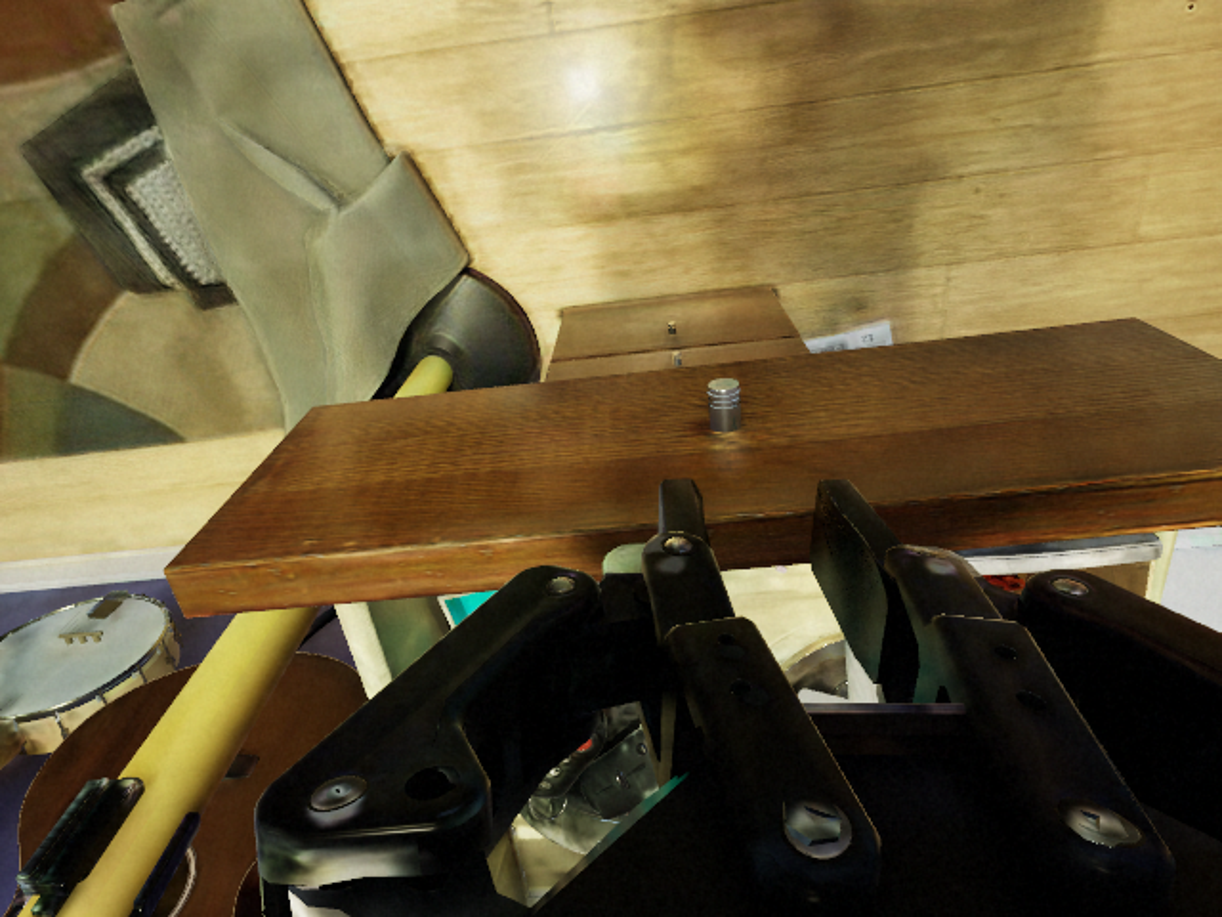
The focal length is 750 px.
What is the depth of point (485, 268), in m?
1.27
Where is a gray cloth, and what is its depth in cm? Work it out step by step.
Position in the image: (333, 234)
Edges: (112, 14), (389, 371)
Apparent size = sqrt((389 - 112)**2 + (371 - 14)**2) = 452 px
Physical size ~ 64.5 cm
Distance from the camera = focal length * physical size / apparent size = 750 * 64.5 / 452 = 107.0 cm
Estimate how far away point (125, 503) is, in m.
1.50
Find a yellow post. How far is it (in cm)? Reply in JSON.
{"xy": [96, 866], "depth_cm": 46.1}
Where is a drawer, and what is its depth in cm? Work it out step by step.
Position in the image: (726, 323)
Edges: (557, 334), (784, 311)
Apparent size = sqrt((784 - 557)**2 + (334 - 311)**2) = 228 px
Physical size ~ 34.9 cm
Distance from the camera = focal length * physical size / apparent size = 750 * 34.9 / 228 = 114.8 cm
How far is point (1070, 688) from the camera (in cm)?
11.6
